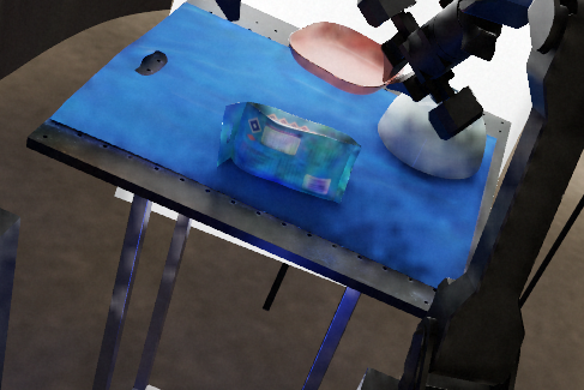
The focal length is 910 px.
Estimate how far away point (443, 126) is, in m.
1.033
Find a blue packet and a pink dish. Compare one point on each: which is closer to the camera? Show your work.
Blue packet: pixel (293, 166), depth ≈ 101.9 cm
Pink dish: pixel (335, 61), depth ≈ 113.1 cm
Depths: 101.9 < 113.1
Closer: blue packet
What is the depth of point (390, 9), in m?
1.008
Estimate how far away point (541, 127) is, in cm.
67.3
